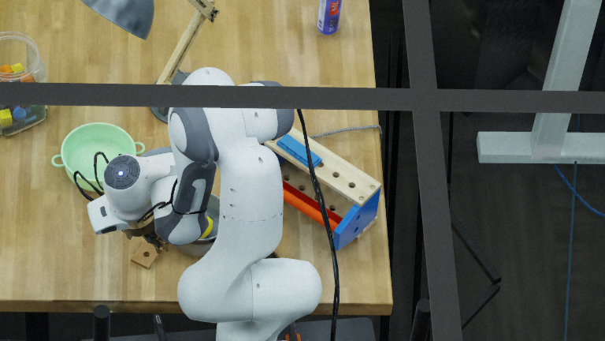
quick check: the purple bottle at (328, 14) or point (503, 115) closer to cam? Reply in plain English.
Weighing the purple bottle at (328, 14) against point (503, 115) for camera distance, the nearer is the purple bottle at (328, 14).
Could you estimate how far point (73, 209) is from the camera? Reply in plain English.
The distance between the lens and point (73, 209) is 4.47m.
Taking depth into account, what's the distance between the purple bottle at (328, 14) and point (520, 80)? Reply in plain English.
The segment joining the purple bottle at (328, 14) and point (520, 80) has a length of 1.15m.
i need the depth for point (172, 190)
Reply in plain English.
The distance from the camera to point (172, 190) is 3.98m.
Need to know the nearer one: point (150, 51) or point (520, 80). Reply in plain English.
Between point (150, 51) and point (520, 80), the one closer to the camera is point (150, 51).
